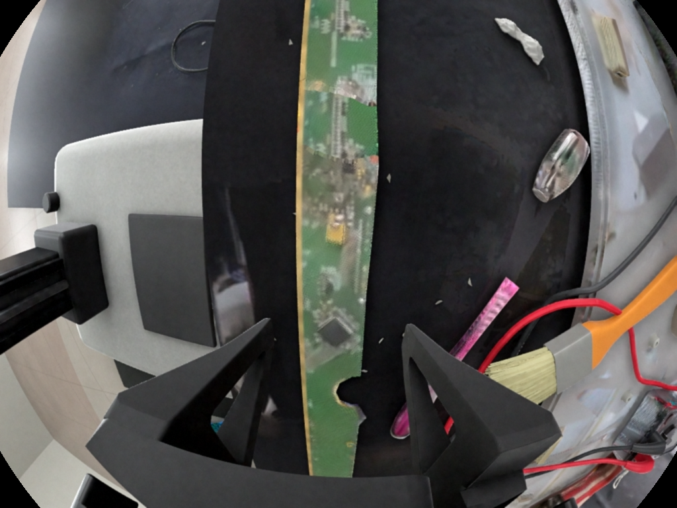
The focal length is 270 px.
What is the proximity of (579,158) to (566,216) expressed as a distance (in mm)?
36

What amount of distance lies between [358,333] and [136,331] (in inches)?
18.23

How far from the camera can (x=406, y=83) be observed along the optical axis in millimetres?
98

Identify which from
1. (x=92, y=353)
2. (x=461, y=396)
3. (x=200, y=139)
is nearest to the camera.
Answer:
(x=461, y=396)

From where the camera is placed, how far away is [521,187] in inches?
4.21

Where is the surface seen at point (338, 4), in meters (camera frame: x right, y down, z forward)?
(0.000, -0.115, 0.086)

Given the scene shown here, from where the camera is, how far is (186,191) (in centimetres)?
31.3

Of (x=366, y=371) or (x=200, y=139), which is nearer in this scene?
(x=366, y=371)

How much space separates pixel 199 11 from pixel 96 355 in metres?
1.154

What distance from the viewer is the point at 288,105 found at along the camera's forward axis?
0.103m

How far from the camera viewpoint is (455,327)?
127mm

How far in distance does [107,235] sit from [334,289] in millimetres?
441

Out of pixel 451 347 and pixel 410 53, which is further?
pixel 451 347

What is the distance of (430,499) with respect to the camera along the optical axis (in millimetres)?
31

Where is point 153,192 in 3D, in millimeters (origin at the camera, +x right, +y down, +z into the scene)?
(-262, -87, 314)

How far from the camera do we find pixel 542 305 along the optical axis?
117mm

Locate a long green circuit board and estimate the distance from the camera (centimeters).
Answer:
(344, 142), 10.5 centimeters

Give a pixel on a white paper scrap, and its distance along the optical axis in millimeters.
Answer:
(525, 40), 83 millimeters

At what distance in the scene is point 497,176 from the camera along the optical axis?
10.7cm

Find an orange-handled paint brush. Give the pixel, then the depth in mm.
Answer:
(542, 378), 94 mm

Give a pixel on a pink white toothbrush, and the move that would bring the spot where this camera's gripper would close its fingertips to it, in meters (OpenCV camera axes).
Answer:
(494, 309), offset (0.074, -0.009, -0.005)
